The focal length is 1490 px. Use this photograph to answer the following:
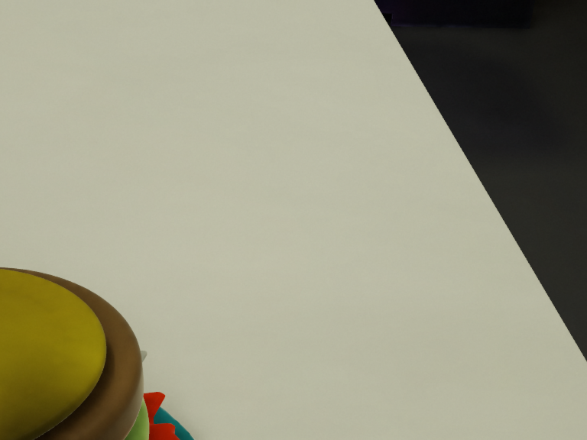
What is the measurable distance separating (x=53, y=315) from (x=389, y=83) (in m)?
0.230

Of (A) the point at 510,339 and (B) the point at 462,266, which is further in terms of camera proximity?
(B) the point at 462,266

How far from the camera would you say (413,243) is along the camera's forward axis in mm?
411

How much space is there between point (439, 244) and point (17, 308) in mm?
161

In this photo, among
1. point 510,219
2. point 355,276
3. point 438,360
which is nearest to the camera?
point 438,360

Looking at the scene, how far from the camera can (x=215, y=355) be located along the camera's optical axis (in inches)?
14.21

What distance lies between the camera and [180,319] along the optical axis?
37.1cm

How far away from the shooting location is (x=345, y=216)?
1.374 feet

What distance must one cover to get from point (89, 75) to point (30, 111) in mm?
31

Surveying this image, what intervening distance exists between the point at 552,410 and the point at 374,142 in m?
0.127

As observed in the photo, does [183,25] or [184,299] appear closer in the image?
[184,299]

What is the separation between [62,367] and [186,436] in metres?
0.057

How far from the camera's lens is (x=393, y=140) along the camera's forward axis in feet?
1.501

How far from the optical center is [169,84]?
0.474 metres

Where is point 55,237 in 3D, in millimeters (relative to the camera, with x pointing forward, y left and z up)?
(396, 63, -5)

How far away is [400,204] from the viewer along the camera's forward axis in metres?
0.427

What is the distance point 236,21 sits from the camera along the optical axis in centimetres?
51.7

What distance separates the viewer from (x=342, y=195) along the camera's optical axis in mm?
428

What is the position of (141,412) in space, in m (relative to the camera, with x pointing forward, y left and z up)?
(0.289, 0.029, -0.037)

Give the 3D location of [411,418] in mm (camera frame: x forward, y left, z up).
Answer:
(348, -28, -46)

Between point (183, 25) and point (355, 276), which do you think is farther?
point (183, 25)

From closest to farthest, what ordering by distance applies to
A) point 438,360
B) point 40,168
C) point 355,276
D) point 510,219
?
point 438,360 → point 355,276 → point 40,168 → point 510,219

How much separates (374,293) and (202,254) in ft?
0.154
